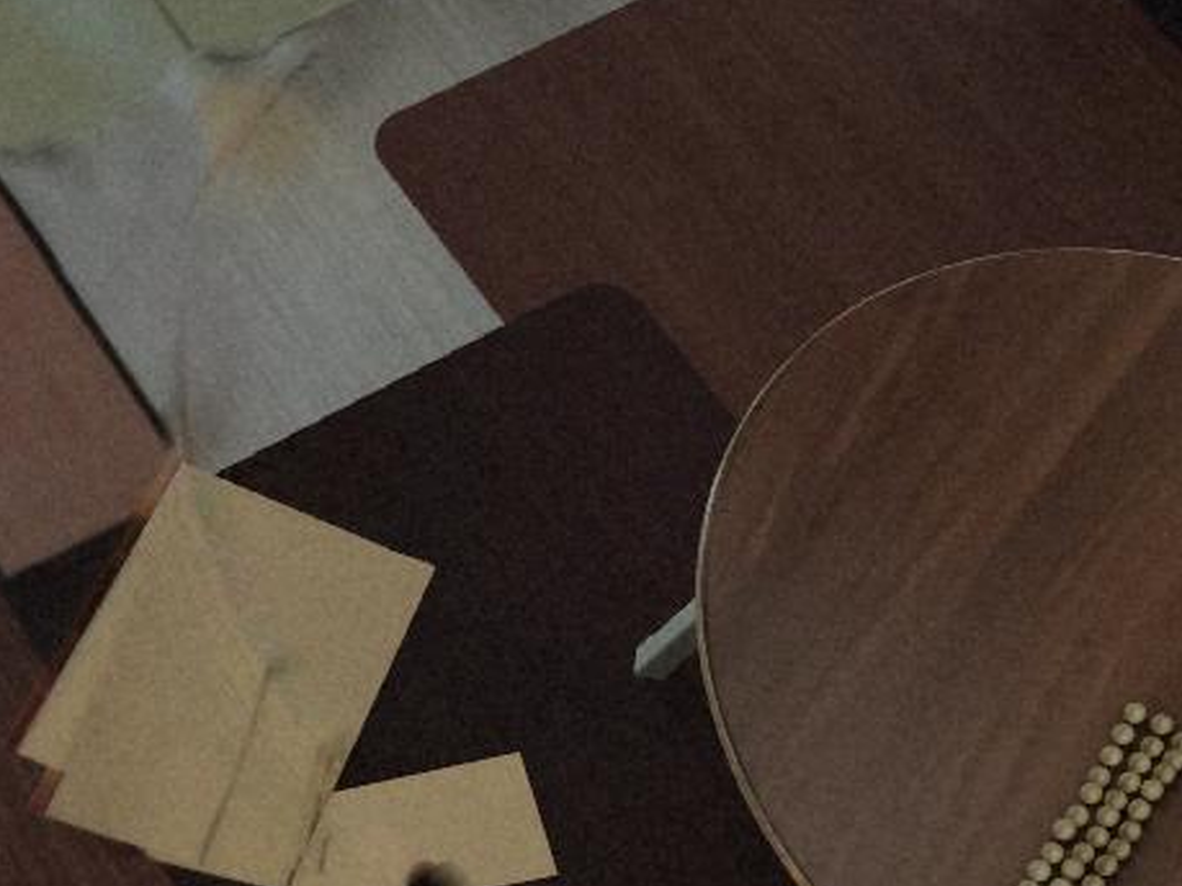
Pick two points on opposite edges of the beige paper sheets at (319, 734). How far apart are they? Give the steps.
Physical size ≈ 30.7 cm
Edges: (256, 885), (396, 551)
Size in the image = √((396 - 256)² + (885 - 551)²) = 362 px
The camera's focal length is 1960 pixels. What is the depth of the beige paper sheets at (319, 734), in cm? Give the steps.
Distance from the camera = focal length × physical size / size in the image = 1960 × 30.7 / 362 = 166.2 cm
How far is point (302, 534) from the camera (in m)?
1.644
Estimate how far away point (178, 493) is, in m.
1.659
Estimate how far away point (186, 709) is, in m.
1.567
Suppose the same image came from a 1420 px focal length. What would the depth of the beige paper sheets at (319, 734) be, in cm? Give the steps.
Distance from the camera = focal length × physical size / size in the image = 1420 × 30.7 / 362 = 120.4 cm
